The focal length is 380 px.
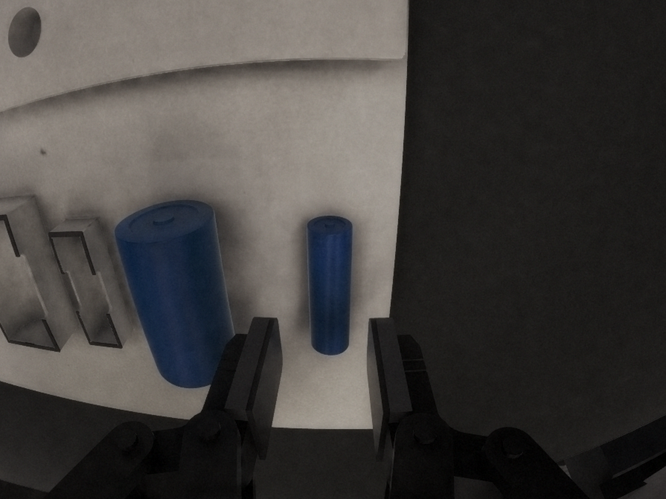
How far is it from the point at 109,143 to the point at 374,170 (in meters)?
0.092

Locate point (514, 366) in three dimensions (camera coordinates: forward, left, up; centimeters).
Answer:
(16.8, -9.0, -5.8)

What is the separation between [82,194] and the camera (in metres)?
0.123

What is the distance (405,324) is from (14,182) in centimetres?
17.9

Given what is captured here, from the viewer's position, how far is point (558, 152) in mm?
120

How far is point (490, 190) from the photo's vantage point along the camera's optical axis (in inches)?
5.02

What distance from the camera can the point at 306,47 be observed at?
0.090 m

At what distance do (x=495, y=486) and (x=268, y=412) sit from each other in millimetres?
60

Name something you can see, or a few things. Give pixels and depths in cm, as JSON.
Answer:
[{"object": "thin blue rod", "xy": [330, 337], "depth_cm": 13.2}, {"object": "large blue cylinder", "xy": [170, 253], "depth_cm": 9.9}]

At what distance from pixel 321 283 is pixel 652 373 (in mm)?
230

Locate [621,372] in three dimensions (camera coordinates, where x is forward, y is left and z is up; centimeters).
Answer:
(17.5, -17.4, -7.4)

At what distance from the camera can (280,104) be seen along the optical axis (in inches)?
4.31

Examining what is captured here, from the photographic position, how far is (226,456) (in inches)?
2.61

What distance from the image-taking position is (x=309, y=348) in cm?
15.4

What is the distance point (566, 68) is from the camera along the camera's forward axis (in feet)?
0.345

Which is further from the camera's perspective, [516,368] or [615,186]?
[516,368]

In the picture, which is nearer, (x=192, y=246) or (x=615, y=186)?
(x=192, y=246)

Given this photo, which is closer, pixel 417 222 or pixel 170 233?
pixel 170 233
